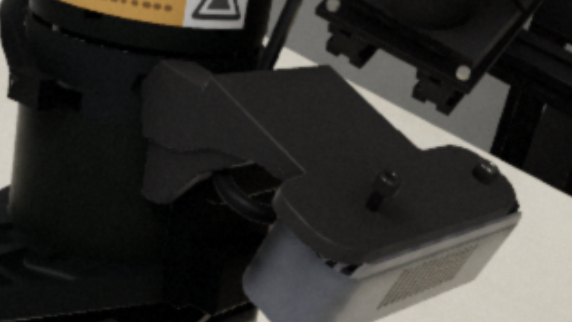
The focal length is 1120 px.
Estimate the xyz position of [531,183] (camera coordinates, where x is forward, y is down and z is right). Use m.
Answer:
(0.742, 0.015, 0.164)

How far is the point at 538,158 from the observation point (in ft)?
4.581

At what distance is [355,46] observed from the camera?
2.562 ft

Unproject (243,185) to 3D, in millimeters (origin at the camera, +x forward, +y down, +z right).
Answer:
(257, 6, -10)

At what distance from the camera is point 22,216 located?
0.887ft

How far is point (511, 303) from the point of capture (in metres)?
0.684

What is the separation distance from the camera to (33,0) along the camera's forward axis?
25.8 cm

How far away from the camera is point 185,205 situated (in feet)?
0.834

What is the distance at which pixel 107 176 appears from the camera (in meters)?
0.256

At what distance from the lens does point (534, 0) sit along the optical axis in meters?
0.791

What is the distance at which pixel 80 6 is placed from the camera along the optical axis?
24.6 cm

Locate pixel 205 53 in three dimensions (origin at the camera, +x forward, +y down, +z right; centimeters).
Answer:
(25.2, -2.4, -1.8)
